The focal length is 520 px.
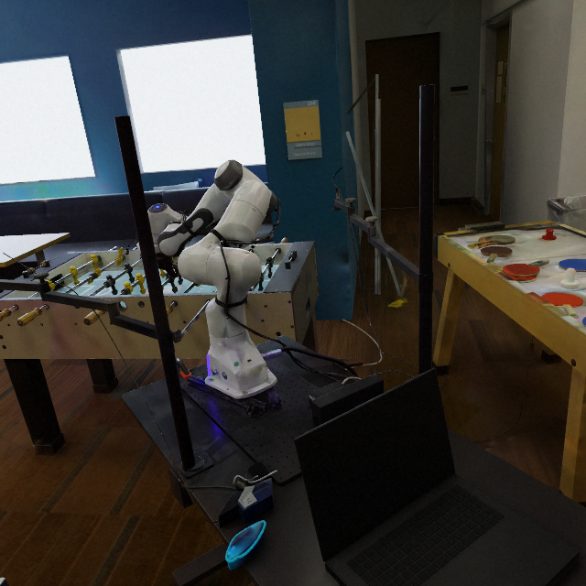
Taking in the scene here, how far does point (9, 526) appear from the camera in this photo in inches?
85.97

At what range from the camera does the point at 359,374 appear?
10.107 feet

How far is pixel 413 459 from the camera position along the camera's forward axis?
1042 millimetres

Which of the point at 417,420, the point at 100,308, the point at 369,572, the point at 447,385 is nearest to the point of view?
the point at 369,572

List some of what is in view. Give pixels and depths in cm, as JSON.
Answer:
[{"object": "adapter", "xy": [249, 506], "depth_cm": 104.6}, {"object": "laptop", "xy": [431, 519], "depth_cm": 99.6}]

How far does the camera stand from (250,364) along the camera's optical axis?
144.2 cm

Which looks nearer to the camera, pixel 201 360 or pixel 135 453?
pixel 135 453

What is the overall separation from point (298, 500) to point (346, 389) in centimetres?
29.7

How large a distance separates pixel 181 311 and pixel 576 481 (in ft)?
5.384

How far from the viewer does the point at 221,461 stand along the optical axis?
48.94 inches

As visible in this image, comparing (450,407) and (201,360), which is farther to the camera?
(201,360)

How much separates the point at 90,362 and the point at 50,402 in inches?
19.69

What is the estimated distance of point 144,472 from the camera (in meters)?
2.435

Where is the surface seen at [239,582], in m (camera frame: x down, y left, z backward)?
(1.018, 0.188, -1.824)

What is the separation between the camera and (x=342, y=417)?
945mm

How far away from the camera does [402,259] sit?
1299 mm

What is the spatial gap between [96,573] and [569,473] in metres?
1.790

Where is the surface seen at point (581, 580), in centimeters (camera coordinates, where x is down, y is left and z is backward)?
(48.4, -48.8, -87.6)
